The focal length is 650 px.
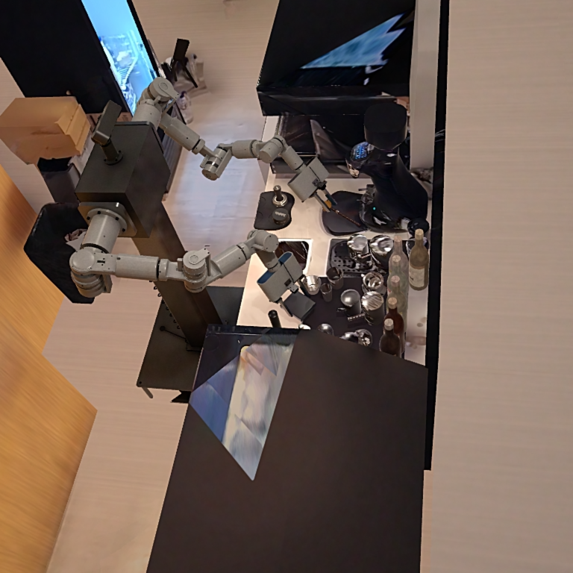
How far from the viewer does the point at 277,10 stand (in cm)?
258.3

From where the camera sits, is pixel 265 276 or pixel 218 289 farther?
pixel 218 289

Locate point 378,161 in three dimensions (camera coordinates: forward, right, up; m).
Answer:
(2.240, 0.318, 0.431)

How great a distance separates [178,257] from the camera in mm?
2548

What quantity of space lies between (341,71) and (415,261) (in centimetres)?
73.0

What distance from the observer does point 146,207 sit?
2188 millimetres

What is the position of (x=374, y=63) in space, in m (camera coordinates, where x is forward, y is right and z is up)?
(2.308, 0.314, 0.791)

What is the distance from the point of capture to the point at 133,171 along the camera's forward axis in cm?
208.6

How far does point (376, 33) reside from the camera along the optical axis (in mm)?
2404

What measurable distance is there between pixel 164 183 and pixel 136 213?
251 millimetres

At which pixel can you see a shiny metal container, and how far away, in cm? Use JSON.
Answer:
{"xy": [380, 246], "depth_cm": 235.6}

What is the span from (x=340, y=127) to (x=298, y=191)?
0.957 ft

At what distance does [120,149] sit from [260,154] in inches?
20.31

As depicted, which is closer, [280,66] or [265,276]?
[265,276]

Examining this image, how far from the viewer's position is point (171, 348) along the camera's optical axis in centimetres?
309.0

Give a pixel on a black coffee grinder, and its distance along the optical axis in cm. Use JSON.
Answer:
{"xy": [398, 195], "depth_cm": 234.3}

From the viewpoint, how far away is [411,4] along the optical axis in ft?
8.097

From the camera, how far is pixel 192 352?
3.057 m
